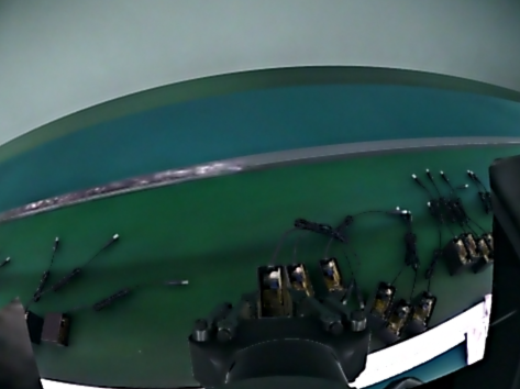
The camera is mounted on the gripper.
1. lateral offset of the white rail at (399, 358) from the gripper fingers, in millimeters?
Should be 163 millimeters to the right.
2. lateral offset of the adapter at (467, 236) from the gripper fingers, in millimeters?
Should be 341 millimeters to the right.
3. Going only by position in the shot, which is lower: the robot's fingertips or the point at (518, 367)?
In the shot, the point at (518, 367) appears lower than the robot's fingertips.
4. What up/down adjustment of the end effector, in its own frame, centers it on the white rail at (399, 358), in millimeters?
The gripper should go 107 millimeters down.
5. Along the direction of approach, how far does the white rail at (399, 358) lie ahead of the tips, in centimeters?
Approx. 2.3 centimeters.
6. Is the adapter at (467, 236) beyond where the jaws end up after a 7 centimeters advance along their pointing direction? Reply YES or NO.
YES
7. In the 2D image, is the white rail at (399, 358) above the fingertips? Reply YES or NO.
NO.
